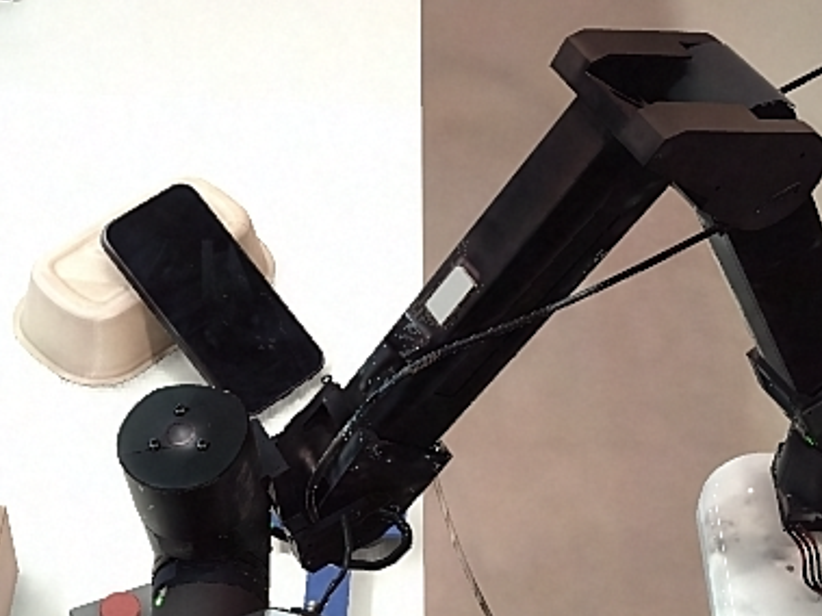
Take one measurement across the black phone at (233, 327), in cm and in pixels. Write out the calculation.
True size ≈ 16.2 cm
Edges: (138, 206), (288, 396)
Apparent size = √((288 - 138)² + (396 - 206)²) = 242 px
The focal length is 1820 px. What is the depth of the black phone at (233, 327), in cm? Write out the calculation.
Distance = focal length · true size / apparent size = 1820 · 16.2 / 242 = 121.8 cm
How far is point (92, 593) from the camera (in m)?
1.10
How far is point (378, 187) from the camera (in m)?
1.36
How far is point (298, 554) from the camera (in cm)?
86.9
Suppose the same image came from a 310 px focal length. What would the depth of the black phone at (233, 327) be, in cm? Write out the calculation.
Distance = focal length · true size / apparent size = 310 · 16.2 / 242 = 20.8 cm
